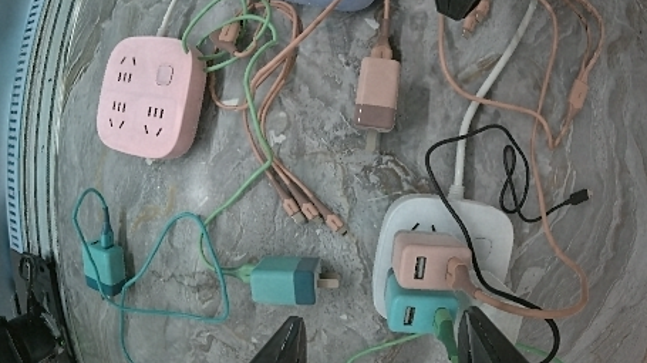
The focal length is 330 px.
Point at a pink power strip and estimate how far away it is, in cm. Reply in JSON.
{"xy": [142, 106], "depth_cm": 22.5}
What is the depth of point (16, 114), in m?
0.261
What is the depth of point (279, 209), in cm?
25.2
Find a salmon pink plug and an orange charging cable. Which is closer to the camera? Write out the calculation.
Salmon pink plug: at (376, 88), depth: about 21.0 cm
Orange charging cable: at (266, 104), depth: about 25.0 cm
Compare the depths: 21.0 < 25.0
Closer to the camera: salmon pink plug
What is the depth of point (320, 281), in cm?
22.3
